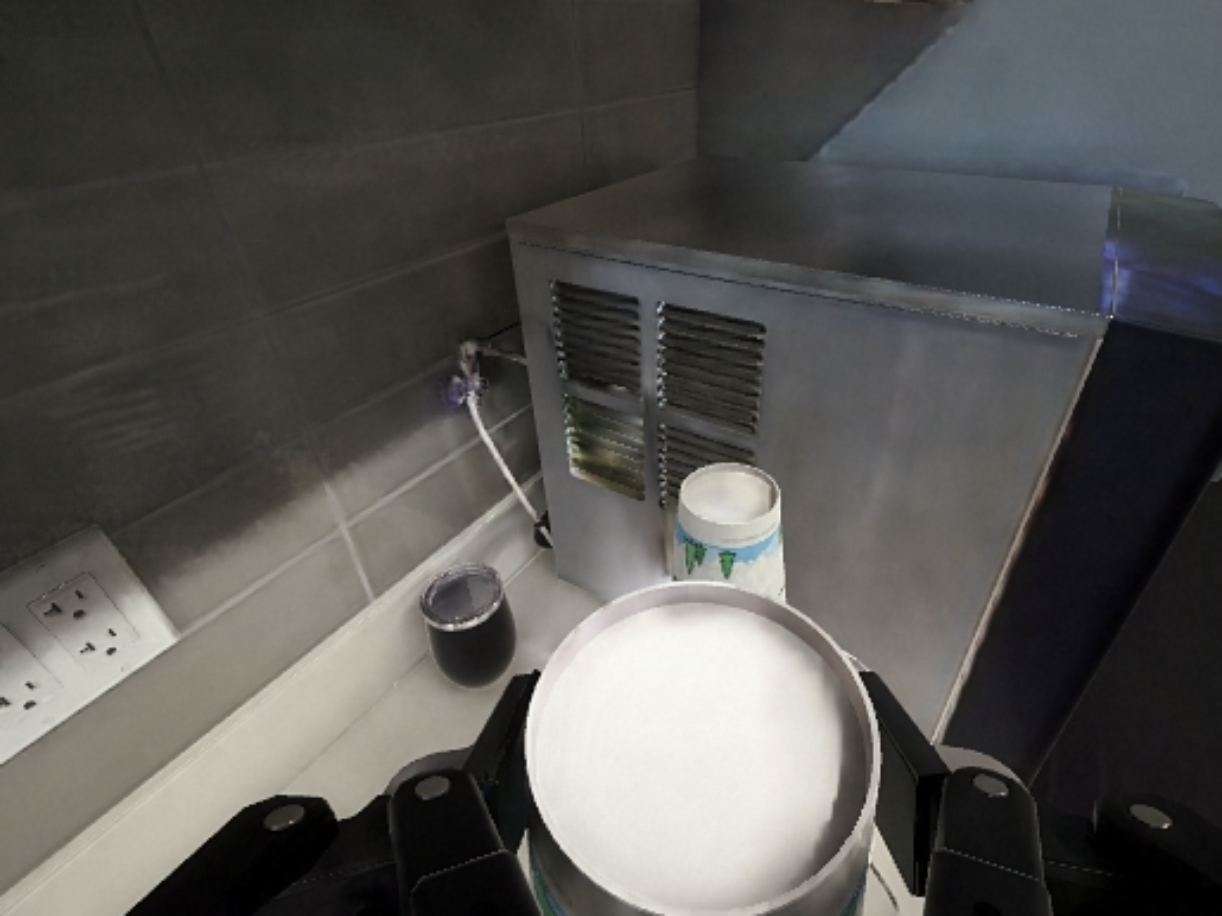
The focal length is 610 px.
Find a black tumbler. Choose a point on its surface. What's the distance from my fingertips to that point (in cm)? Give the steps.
Where the fingertips would meet: pixel (693, 704), depth ≈ 14.1 cm
Black tumbler: pixel (473, 658), depth ≈ 61.1 cm
Ahead = object depth − fingertip depth = 61.1 − 14.1 = 47.0 cm
Right of the fingertips ≈ -19.3 cm
Down from the fingertips ≈ 16.2 cm
Distance = √(ahead² + right² + down²) = √(47.0² + (-19.3)² + 16.2²) = 53.3 cm
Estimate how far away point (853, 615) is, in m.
0.552
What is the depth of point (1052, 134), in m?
0.705
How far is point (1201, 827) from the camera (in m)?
0.080
